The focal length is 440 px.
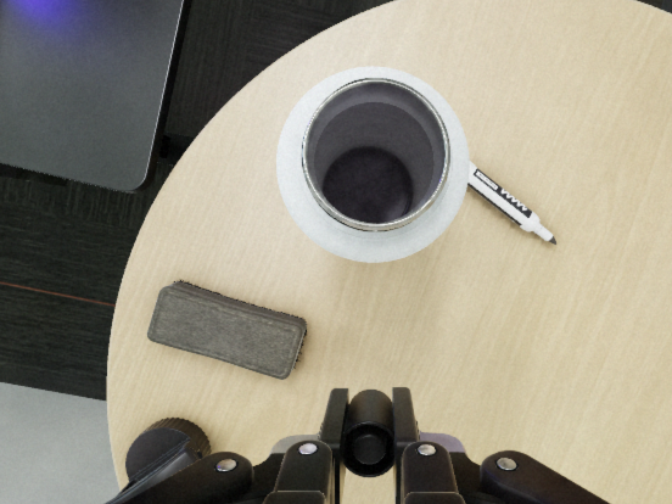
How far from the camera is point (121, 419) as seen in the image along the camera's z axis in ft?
1.396

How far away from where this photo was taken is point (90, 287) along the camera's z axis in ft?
3.730

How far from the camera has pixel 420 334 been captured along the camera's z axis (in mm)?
404

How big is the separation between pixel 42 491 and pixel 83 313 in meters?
0.455

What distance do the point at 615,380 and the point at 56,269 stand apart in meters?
1.203

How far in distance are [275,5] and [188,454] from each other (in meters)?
1.030

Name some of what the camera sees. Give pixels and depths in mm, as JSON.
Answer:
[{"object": "dry erase marker", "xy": [482, 188], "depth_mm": 374}, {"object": "dark grey whiteboard eraser", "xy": [264, 340], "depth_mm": 383}, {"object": "white bottle", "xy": [392, 183], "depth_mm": 385}]

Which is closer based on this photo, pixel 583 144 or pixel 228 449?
pixel 583 144

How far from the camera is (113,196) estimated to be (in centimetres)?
111.9

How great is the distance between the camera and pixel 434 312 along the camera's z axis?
401 millimetres

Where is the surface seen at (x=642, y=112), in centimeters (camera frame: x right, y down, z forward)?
(28.3, -12.9, 37.7)

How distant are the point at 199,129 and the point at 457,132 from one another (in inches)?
39.81

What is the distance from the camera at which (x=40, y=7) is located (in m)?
0.394

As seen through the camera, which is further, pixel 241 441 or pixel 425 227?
pixel 241 441

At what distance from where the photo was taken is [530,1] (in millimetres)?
377

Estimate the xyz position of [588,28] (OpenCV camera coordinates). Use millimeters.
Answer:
(230, -203, 376)

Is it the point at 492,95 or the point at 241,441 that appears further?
the point at 241,441

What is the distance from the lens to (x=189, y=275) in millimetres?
413
